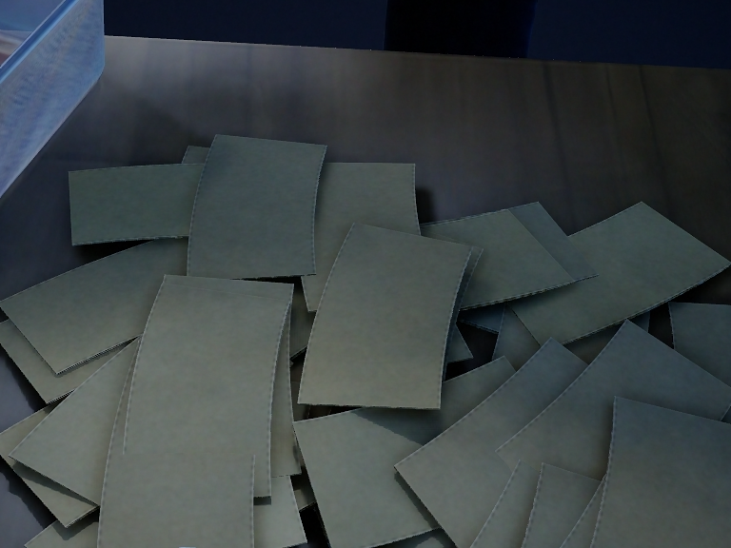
**Which is further off, the point at x=570, y=281 or the point at x=598, y=3?**
point at x=598, y=3

**Compared to the point at x=165, y=426, how much farther from the lens is the rectangular card at x=234, y=206? Answer in centimeters.**
11.1

**The point at x=641, y=489 — depth? Answer in centimeters.**
57.7

**Are the camera and the point at x=142, y=401 separated by more than 44 centimetres?**
Yep.

**What depth does the camera see the point at x=452, y=547 at? Answer in centimeters.**
55.8

**Give me the depth of the point at x=138, y=538. Answer in centimeters.**
53.7

